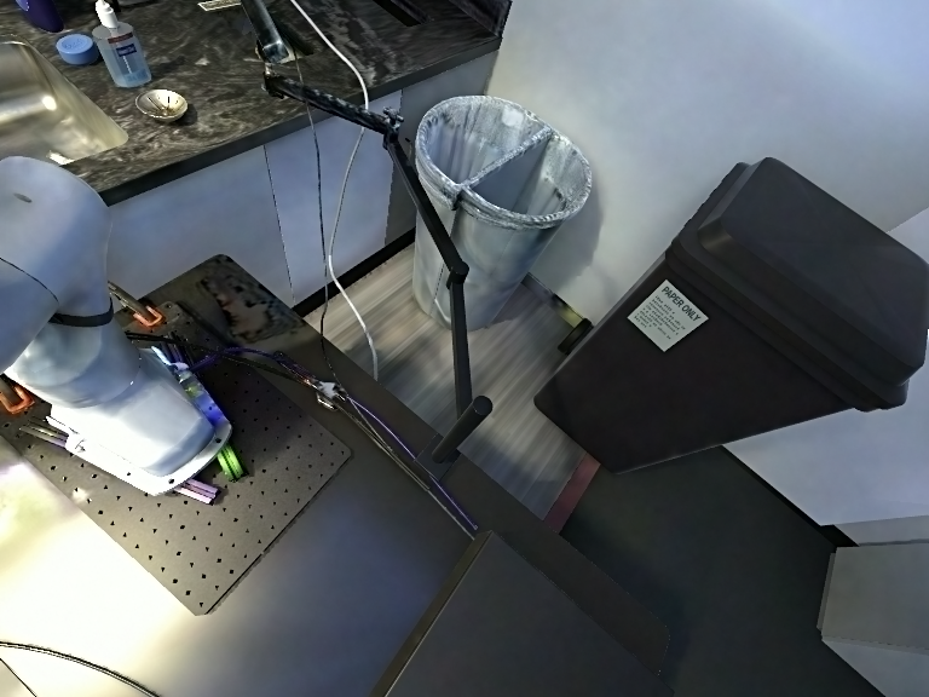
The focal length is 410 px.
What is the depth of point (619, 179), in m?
1.466
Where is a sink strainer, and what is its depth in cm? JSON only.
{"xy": [159, 104], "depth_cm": 87.5}
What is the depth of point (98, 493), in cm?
61.6
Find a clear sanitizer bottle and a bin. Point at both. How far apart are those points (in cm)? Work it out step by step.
Clear sanitizer bottle: at (130, 55), depth ≈ 84.6 cm
Bin: at (803, 311), depth ≈ 87.0 cm
Difference in the image plane ≈ 149.0 cm
Depth difference = 87.0 − 84.6 = 2.4 cm
Distance = √(difference in the image plane² + depth difference²) = √(149.0² + 2.4²) = 149.0 cm
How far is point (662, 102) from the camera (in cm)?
124.5
